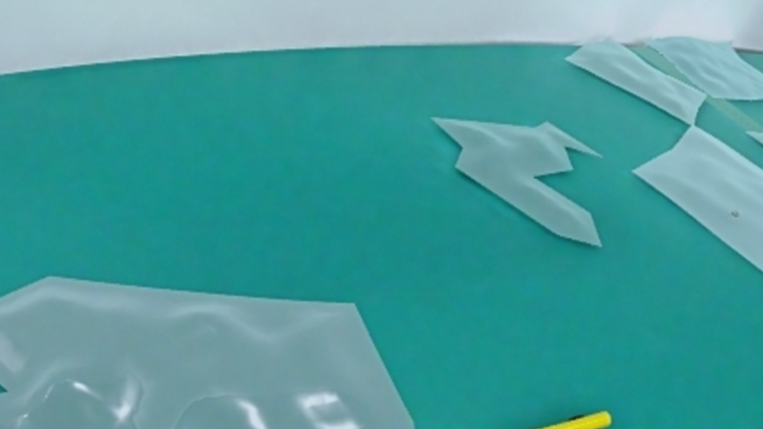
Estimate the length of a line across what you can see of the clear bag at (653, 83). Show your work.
Actual size ≈ 10.5 cm
Edges: (582, 46), (697, 106)
Size in the image = sqrt((697 - 582)^2 + (106 - 46)^2) = 130 px
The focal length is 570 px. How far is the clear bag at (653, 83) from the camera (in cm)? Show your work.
Depth = focal length * actual size / size in the image = 570 * 10.5 / 130 = 46.0 cm
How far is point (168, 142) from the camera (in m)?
0.234
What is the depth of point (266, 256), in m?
0.195
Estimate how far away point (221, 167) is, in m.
0.230
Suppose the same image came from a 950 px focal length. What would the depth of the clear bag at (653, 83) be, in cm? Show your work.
Depth = focal length * actual size / size in the image = 950 * 10.5 / 130 = 76.7 cm
